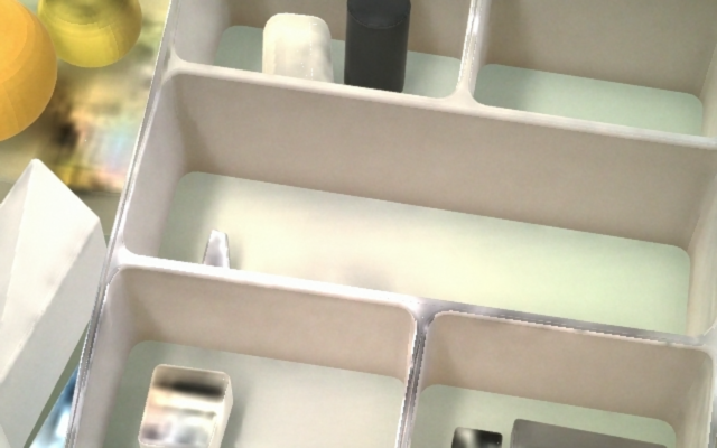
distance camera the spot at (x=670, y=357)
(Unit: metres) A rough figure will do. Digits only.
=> 0.30
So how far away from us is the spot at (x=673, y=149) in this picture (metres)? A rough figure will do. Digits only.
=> 0.32
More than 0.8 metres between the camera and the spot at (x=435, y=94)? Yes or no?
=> No.
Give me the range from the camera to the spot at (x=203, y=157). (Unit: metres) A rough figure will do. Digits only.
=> 0.36
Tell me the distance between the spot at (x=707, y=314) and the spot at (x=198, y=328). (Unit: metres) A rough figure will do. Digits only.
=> 0.11
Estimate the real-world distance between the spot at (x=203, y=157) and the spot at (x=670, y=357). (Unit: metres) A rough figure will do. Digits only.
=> 0.12
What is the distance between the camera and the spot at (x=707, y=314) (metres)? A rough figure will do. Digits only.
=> 0.31
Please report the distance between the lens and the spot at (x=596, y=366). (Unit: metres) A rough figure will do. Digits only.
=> 0.31
